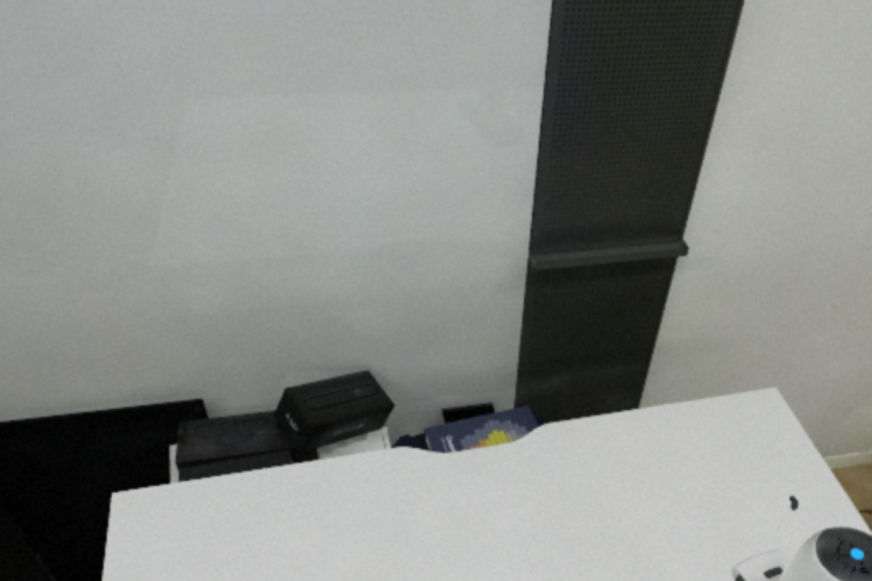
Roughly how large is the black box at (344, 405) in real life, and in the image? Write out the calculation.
True size ≈ 21.2 cm
Edge pixels: (280, 424), (385, 393)
Size in pixels = √((385 - 280)² + (424 - 393)²) = 109 px
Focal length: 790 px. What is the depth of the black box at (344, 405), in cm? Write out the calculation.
Depth = focal length × true size / size in pixels = 790 × 21.2 / 109 = 153.7 cm
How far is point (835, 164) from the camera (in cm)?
153.6
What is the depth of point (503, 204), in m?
1.418
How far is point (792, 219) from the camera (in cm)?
161.0
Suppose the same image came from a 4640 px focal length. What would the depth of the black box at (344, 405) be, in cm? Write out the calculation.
Depth = focal length × true size / size in pixels = 4640 × 21.2 / 109 = 902.5 cm
